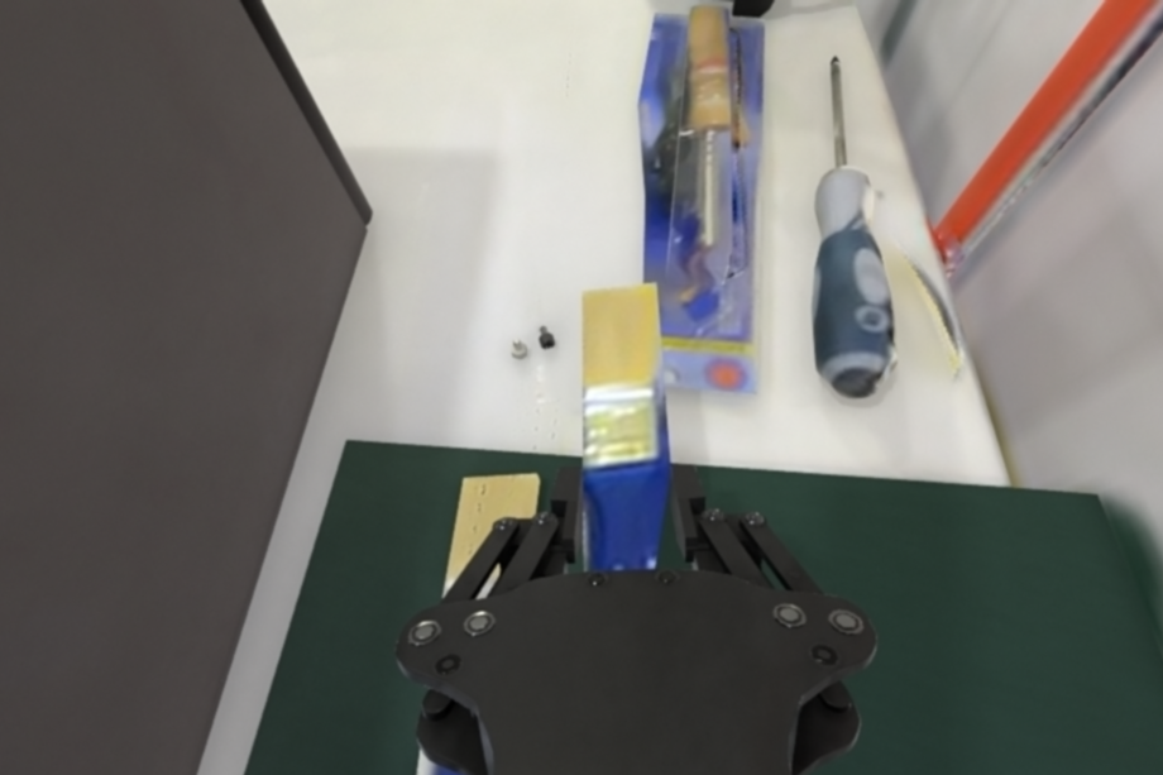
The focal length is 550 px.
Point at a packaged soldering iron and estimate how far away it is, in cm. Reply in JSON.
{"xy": [716, 320], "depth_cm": 25.9}
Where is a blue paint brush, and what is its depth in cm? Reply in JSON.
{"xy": [614, 325], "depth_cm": 20.1}
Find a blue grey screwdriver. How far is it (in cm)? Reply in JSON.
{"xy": [840, 315], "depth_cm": 22.7}
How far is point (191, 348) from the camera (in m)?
0.175
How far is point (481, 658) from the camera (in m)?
0.099
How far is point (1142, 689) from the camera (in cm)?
19.1
